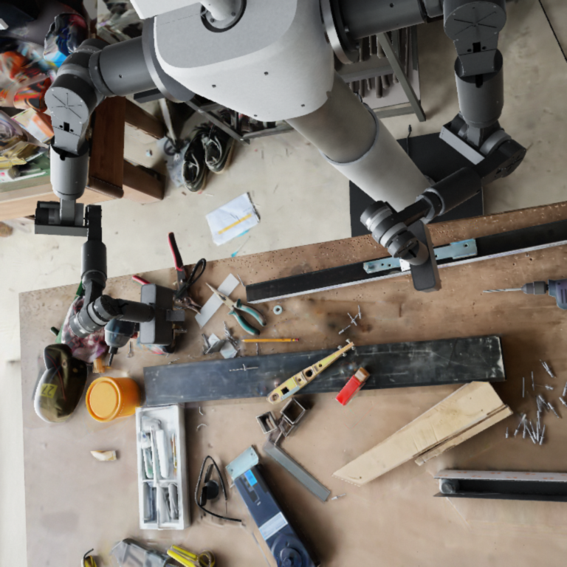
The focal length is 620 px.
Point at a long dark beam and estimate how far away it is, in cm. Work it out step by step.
Position in the image: (453, 365)
Edges: (323, 369), (504, 358)
Span in pixels = sqrt((504 - 323)^2 + (369 - 358)^2) = 181 px
Actual span: about 42.2 cm
Depth = focal length * actual span / span in pixels = 620 * 42.2 / 181 = 144.6 cm
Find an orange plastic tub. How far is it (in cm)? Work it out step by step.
Position in the image: (116, 404)
Edges: (85, 399), (141, 399)
Span in pixels = 141 - 85 = 56 px
Actual span: about 15.3 cm
Depth = focal length * actual span / span in pixels = 620 * 15.3 / 56 = 169.4 cm
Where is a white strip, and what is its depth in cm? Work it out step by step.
Position in the image: (210, 309)
Edges: (197, 323), (218, 297)
Span in pixels = sqrt((218 - 197)^2 + (323 - 297)^2) = 33 px
Actual span: about 9.6 cm
Depth = focal length * actual span / span in pixels = 620 * 9.6 / 33 = 180.4 cm
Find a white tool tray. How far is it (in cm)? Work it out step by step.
Position in the image: (173, 418)
Edges: (160, 403), (165, 529)
Span in pixels = sqrt((165 - 160)^2 + (529 - 403)^2) = 126 px
Actual span: about 33.5 cm
Depth = focal length * actual span / span in pixels = 620 * 33.5 / 126 = 164.8 cm
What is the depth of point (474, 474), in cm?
136.4
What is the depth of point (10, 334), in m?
3.237
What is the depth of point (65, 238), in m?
3.154
